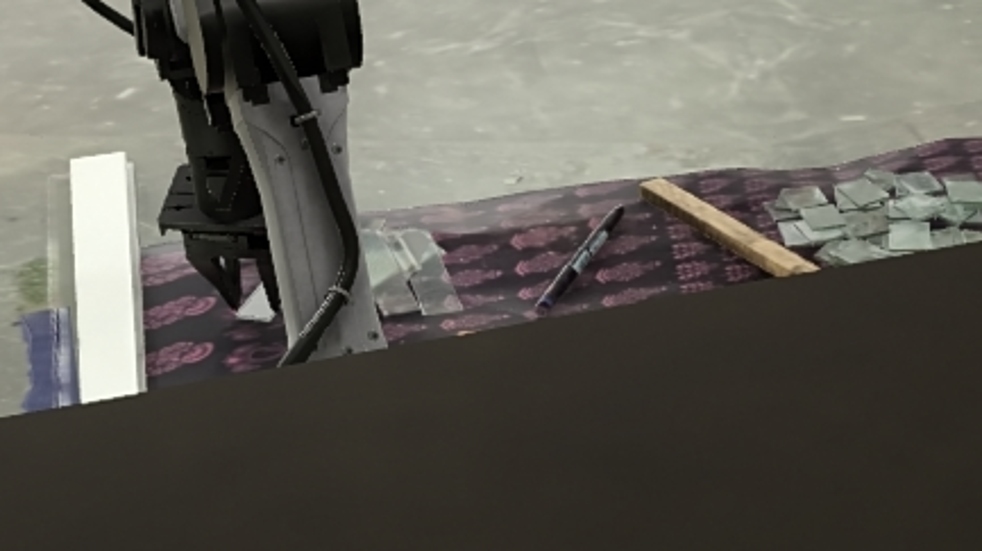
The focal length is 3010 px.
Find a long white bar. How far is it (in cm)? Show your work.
Location: (96, 284)
Opposite edges: (75, 278), (140, 276)
Span in the image = √((140 − 75)² + (278 − 276)²) = 65 px
Physical span ≈ 4.8 cm
Depth = focal length × physical span ÷ span in the image = 3010 × 4.8 ÷ 65 = 222.3 cm
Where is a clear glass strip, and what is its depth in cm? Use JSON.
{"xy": [436, 289], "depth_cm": 212.2}
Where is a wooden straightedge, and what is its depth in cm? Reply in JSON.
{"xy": [665, 193], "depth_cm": 218.1}
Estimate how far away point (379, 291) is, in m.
2.11
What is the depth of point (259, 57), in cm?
168.1
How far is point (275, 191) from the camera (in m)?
1.67
